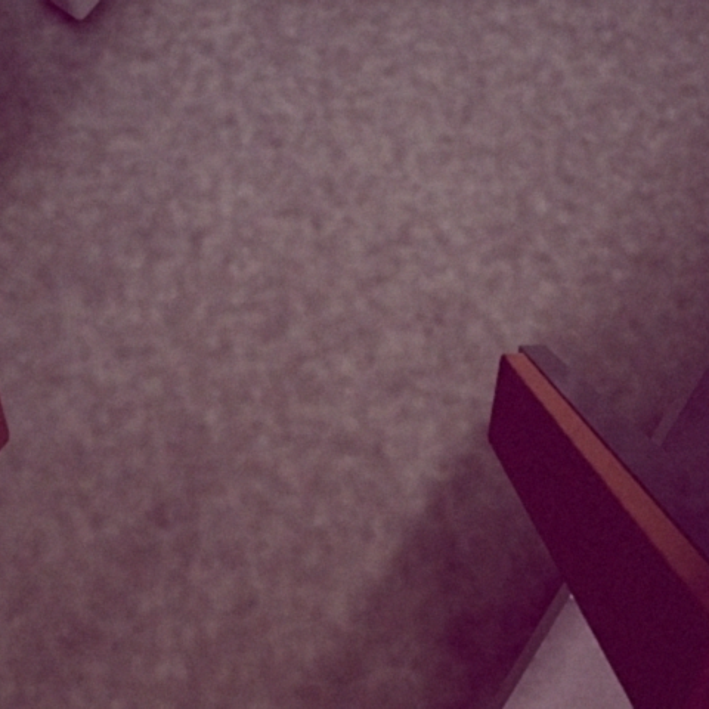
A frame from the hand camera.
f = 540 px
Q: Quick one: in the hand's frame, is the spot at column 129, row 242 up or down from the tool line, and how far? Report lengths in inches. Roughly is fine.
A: Shift 2 in down.
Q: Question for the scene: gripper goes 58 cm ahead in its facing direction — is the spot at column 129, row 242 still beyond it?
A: no
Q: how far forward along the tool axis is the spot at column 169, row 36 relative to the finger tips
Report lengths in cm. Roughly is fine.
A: Approximately 41 cm.
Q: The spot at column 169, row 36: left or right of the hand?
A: Left, no doubt.
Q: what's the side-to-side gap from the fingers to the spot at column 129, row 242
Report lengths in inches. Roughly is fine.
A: Best guess: 5 in to the left.
